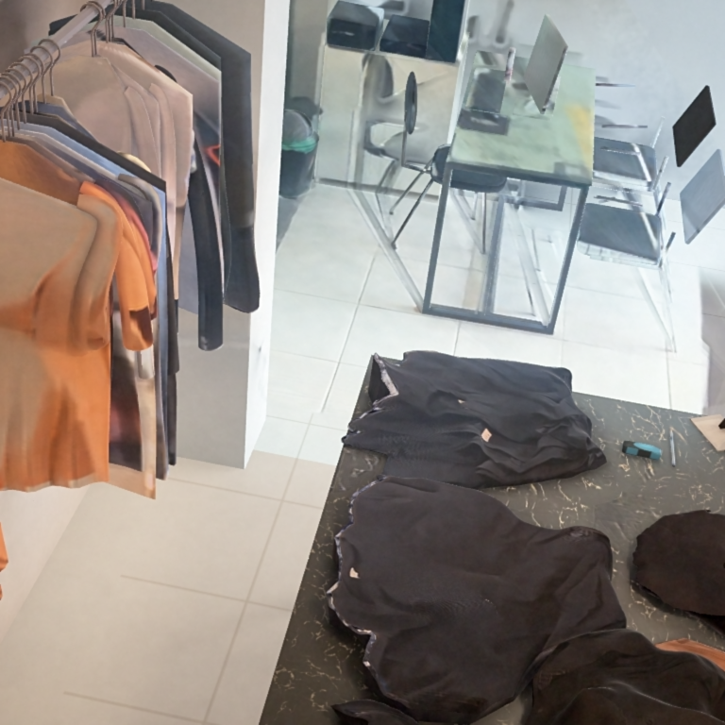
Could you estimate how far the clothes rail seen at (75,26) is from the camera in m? 2.11
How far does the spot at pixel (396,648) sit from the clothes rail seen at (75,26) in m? 1.30
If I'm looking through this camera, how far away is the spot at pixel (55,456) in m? 2.20
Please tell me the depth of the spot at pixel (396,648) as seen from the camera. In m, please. 2.11
